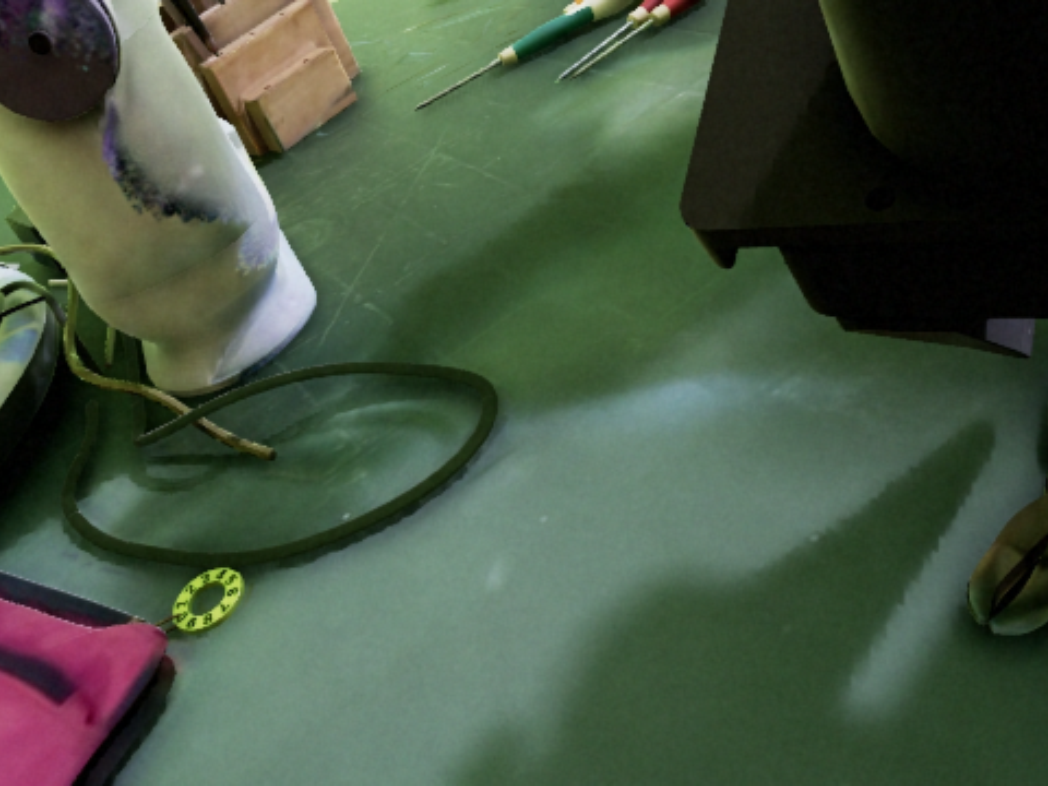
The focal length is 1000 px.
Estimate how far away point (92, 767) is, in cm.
24.8
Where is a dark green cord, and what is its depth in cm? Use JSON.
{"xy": [330, 536], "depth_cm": 28.2}
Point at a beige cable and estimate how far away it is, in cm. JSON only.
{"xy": [73, 359], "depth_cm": 37.3}
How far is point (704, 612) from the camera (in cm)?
22.1
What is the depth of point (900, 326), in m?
0.167
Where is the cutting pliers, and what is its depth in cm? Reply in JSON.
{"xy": [1046, 531], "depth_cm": 19.8}
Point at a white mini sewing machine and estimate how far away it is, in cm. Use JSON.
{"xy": [195, 247], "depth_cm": 34.2}
